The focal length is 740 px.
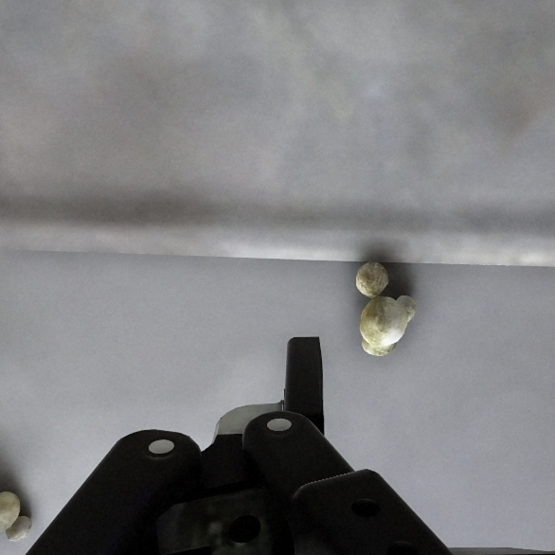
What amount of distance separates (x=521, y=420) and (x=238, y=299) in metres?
0.092

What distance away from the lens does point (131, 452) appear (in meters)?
0.112

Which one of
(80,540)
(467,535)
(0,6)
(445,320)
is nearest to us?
(80,540)

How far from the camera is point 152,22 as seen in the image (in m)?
0.185

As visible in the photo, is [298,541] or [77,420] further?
[77,420]

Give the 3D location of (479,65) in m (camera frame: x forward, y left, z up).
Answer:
(0.187, -0.051, 0.053)

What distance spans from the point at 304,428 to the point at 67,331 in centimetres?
11.6

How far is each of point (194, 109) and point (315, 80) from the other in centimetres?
3.2

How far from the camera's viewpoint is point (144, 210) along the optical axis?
0.652 ft

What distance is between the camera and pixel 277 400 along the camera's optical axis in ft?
0.721

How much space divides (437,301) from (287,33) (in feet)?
0.274

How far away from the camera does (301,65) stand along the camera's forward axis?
0.615 ft

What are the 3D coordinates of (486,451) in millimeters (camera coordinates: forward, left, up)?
(225, -63, -52)

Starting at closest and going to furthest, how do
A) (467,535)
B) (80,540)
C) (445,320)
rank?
1. (80,540)
2. (445,320)
3. (467,535)

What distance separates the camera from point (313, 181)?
197 mm

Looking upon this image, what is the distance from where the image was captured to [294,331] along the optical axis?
0.698ft

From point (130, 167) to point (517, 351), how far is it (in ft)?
0.395

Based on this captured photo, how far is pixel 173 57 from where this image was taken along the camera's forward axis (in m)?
0.187

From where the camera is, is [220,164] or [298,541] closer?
[298,541]

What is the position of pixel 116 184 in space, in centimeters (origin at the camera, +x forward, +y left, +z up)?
(19.7, 4.3, 2.5)

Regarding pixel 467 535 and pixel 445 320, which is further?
pixel 467 535

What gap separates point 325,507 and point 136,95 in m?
0.130

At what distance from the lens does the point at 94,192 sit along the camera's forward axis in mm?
198
